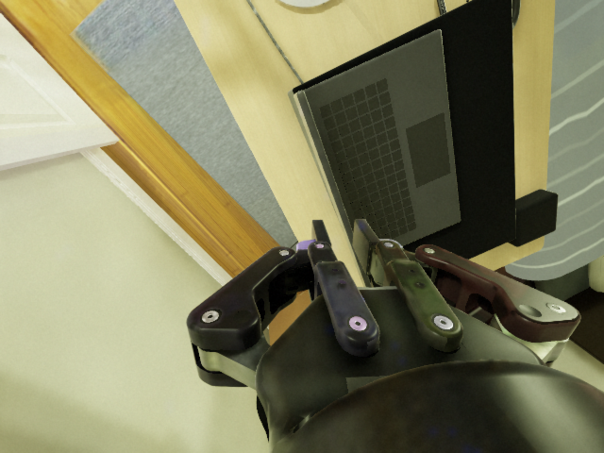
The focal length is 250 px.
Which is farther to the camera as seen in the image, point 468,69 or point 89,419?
point 89,419

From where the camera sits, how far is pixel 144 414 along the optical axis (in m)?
0.731

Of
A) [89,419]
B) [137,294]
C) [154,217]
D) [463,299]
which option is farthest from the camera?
[154,217]

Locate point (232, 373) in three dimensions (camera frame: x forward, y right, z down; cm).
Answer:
(7.9, -2.2, 4.7)

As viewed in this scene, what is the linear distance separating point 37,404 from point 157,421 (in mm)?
316

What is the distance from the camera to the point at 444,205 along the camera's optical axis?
19.11 inches

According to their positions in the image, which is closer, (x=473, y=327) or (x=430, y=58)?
(x=473, y=327)

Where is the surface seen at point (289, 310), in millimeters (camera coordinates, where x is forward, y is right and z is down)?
(1715, -88, 578)

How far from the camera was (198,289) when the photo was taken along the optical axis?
1297mm

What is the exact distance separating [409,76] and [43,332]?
996mm

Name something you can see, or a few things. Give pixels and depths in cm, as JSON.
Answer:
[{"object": "laptop", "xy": [409, 175], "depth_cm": 44.7}]

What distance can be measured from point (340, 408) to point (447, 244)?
597 mm

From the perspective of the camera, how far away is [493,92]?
1.389ft

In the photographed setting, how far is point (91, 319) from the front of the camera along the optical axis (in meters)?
0.751

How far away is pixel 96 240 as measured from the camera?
92.5 centimetres

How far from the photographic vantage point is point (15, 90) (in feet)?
2.686

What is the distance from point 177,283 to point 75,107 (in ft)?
2.832

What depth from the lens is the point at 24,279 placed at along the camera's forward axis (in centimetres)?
66.0
